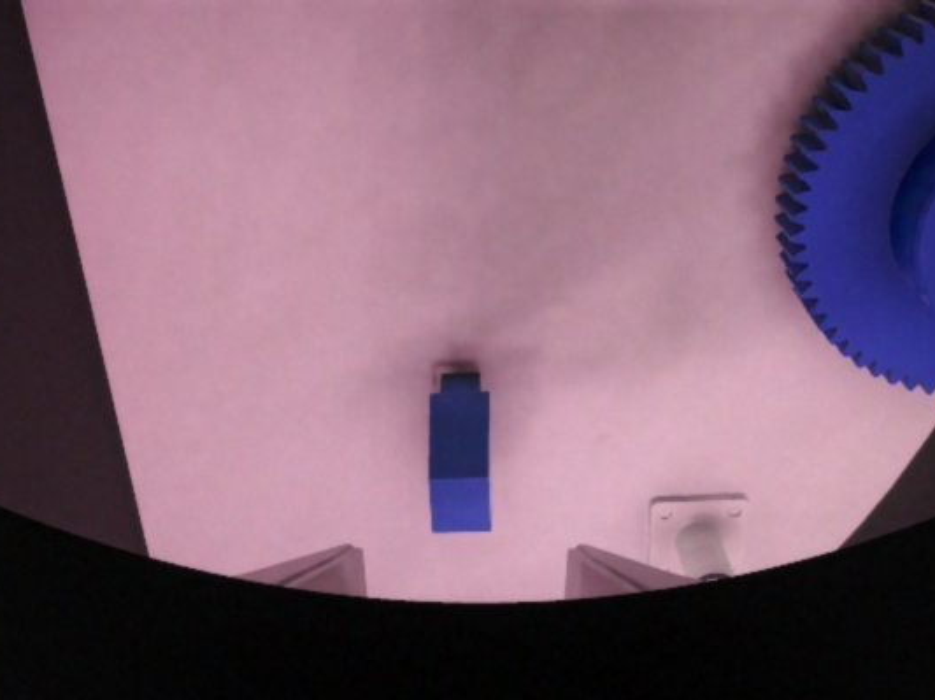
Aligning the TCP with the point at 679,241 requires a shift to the right.
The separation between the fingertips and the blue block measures 2.8 centimeters.
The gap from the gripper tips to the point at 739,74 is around 8.2 centimeters.
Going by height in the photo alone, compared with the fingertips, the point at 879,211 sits higher.
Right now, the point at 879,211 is 8.0 centimeters from the gripper tips.
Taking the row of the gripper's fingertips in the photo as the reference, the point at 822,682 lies below it.
